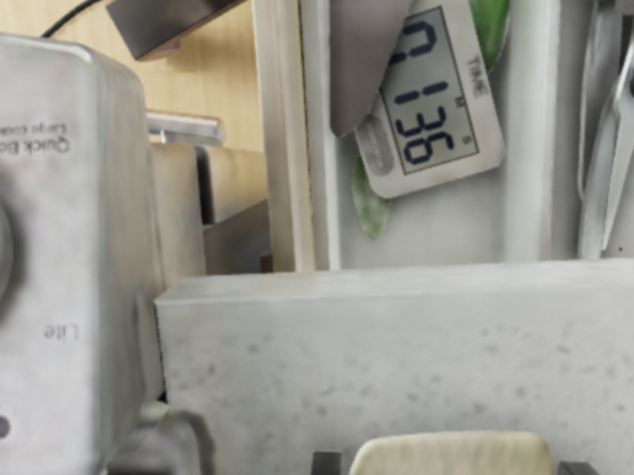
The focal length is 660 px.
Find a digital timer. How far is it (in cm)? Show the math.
Position in the image: (427, 89)
Opposite edges: (401, 29), (440, 183)
Apparent size = sqrt((440 - 401)^2 + (183 - 29)^2) = 159 px
Actual size ≈ 6.7 cm
Depth = focal length * actual size / apparent size = 660 * 6.7 / 159 = 27.8 cm
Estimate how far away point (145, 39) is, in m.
0.862
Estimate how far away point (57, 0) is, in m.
0.976
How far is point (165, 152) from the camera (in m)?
0.211
